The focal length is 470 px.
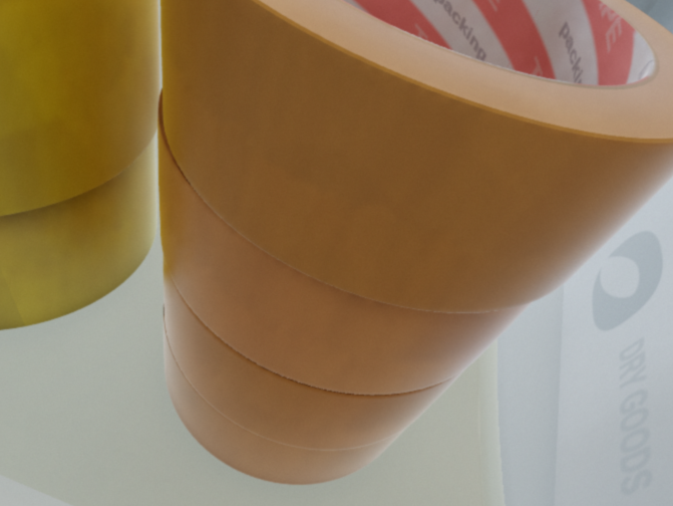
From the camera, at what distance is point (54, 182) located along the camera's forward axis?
0.417 feet

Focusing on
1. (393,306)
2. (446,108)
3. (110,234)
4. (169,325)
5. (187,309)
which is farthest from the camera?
(110,234)

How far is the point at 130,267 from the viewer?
0.190m

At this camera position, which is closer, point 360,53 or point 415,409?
point 360,53

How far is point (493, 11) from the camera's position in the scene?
0.121 m

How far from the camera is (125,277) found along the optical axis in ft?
0.623

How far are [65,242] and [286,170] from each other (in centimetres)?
11.9

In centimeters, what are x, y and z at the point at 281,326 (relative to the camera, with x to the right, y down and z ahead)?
(-1.1, 1.5, 8.9)

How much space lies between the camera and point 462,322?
0.087 meters

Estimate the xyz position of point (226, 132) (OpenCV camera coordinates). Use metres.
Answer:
(-0.016, -0.017, 0.068)

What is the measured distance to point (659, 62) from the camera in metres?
0.083

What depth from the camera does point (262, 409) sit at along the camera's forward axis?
0.114m

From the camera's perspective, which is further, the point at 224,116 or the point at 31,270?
the point at 31,270

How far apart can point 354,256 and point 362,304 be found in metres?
0.013

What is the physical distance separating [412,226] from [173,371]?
0.357 ft

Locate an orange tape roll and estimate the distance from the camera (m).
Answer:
(219, 386), 0.117 m

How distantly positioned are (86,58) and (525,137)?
107 mm

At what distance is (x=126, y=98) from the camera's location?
0.135 m
